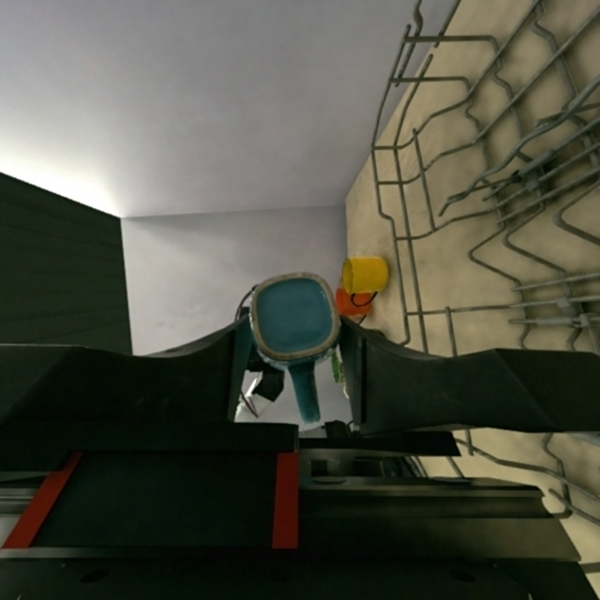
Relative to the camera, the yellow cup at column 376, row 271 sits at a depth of 0.399 m.
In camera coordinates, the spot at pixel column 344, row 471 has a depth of 0.058 m.
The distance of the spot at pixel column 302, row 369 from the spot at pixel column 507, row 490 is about 0.088 m.
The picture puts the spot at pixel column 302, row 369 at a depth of 0.108 m.
